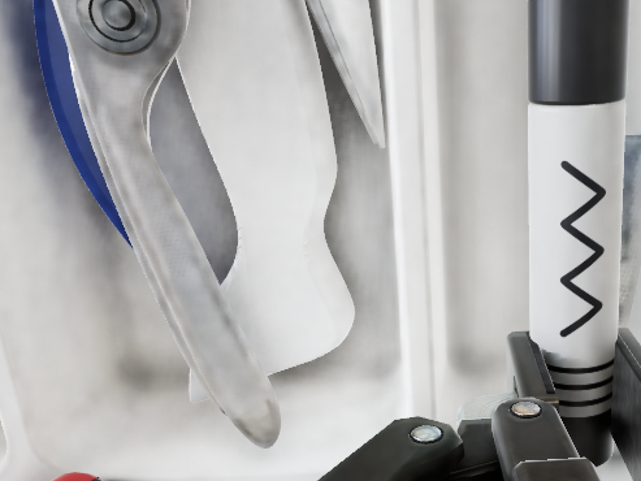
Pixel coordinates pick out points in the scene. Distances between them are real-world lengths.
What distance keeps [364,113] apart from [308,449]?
0.084 m

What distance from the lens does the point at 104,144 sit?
0.156 metres

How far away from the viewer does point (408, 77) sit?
14.5 cm

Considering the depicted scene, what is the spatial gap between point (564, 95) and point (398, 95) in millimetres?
32

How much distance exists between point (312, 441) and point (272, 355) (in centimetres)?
2.5

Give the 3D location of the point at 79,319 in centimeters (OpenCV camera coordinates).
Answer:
(-6.0, 2.1, 20.1)

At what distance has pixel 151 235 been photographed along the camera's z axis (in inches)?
6.33

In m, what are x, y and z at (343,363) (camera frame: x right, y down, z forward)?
(0.007, 0.036, 0.210)

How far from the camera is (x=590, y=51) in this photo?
131 mm

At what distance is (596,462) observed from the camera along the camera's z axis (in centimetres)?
15.3

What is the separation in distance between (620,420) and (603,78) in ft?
0.232

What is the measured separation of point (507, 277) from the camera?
0.197m

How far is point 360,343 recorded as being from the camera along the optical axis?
0.208 m

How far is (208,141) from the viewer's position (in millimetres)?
180
